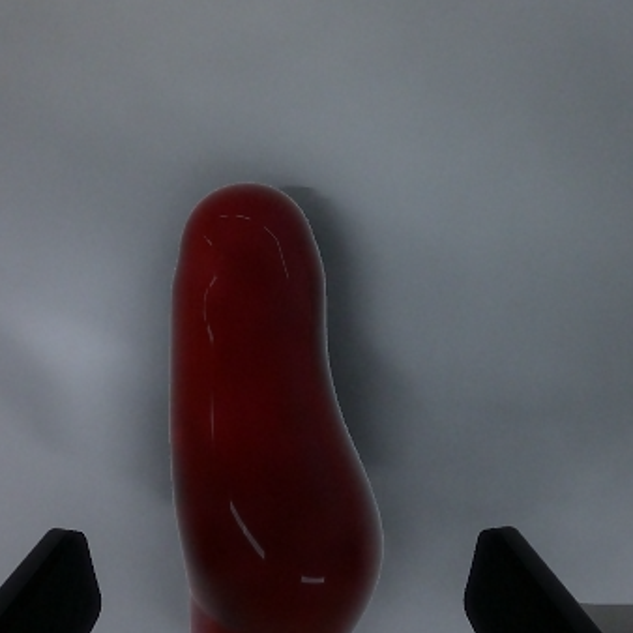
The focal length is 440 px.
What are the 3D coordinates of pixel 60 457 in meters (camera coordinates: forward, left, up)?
(0.100, 0.067, -0.039)

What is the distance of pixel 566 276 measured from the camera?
0.335 ft

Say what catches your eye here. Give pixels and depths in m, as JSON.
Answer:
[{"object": "red chili pepper", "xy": [261, 308], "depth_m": 0.069}]

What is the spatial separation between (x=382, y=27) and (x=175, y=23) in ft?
0.170

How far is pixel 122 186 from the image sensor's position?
0.092m

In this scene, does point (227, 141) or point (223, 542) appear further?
point (227, 141)

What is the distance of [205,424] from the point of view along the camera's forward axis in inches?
2.71

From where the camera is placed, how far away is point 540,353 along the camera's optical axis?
104 millimetres

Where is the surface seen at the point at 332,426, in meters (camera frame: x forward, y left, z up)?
(0.075, -0.003, -0.019)

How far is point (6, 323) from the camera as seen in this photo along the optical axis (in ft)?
0.310

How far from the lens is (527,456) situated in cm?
10.8

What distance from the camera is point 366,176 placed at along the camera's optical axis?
3.77 inches

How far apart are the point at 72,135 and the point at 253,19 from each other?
0.174ft

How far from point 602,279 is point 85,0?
15.9 cm

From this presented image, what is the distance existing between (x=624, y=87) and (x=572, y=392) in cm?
9.0

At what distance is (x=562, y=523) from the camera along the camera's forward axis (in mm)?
113

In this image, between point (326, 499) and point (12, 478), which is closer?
point (326, 499)

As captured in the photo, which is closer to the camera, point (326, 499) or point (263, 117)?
point (326, 499)
